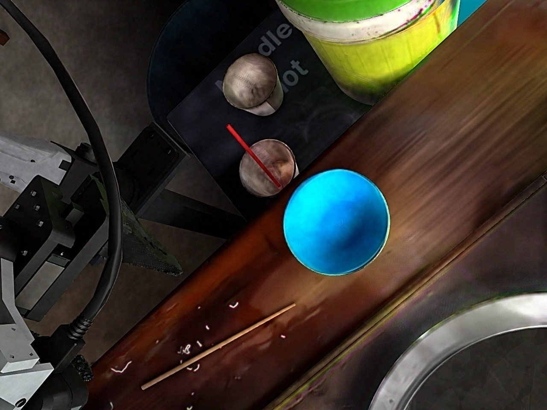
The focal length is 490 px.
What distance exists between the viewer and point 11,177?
1.650 ft

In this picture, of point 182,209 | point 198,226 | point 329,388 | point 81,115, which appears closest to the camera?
point 81,115

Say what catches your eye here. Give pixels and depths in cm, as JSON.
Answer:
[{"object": "wooden chopstick", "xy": [235, 335], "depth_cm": 62.3}, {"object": "small white cup", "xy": [243, 89], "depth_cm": 83.7}, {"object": "blue bowl", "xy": [328, 230], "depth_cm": 59.8}]

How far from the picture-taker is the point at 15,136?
20.44 inches

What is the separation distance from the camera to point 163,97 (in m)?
1.187

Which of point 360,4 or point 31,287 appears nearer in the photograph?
point 31,287

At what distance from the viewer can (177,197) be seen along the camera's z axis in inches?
32.37

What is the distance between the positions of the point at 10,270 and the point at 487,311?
442 mm

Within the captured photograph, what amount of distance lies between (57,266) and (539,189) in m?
0.482

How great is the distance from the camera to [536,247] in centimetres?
51.9

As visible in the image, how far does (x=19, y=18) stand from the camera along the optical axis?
247mm

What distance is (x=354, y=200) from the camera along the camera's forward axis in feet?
1.923

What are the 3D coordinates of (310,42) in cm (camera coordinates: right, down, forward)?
(4.8, -20.9, 62.9)

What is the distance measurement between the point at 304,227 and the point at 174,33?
2.592ft

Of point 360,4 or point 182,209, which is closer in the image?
point 360,4

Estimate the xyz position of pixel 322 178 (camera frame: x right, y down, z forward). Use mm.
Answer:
(57, -31, 571)

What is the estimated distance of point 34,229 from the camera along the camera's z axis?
9.97 inches

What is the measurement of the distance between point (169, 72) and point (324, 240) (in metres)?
0.794
